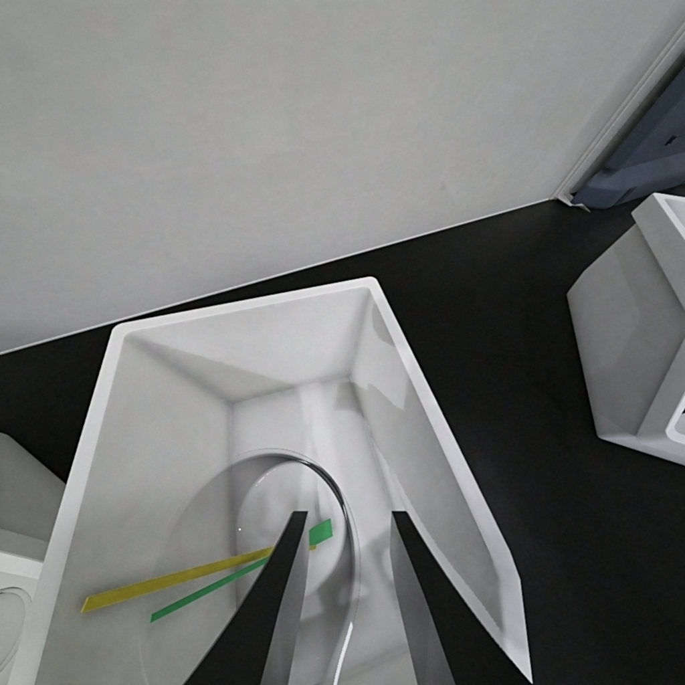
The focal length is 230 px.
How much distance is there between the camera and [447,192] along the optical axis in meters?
0.320

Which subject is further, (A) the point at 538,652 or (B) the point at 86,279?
(B) the point at 86,279

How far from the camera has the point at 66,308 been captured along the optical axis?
0.237 m

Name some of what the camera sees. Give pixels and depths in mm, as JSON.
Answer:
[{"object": "yellow stick", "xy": [186, 574], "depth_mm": 97}, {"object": "green stick", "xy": [178, 604], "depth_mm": 91}]

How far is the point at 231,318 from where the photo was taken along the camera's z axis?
5.38 inches

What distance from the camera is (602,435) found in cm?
20.4

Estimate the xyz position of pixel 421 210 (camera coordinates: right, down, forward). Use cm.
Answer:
(11.4, -19.1, 32.6)

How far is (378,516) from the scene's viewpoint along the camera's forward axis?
0.574 ft

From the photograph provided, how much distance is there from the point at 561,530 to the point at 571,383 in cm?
13.9

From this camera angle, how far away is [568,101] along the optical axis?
0.284 m

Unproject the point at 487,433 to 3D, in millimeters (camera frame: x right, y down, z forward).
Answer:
(135, 85, 210)

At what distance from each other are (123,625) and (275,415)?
0.441ft

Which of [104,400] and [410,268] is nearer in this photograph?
[104,400]

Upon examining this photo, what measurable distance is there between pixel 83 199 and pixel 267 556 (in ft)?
0.958

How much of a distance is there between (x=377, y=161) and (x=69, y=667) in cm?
37.1

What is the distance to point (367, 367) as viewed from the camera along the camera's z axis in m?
0.176

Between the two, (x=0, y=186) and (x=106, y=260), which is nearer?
(x=0, y=186)

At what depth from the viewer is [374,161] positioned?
0.246 metres
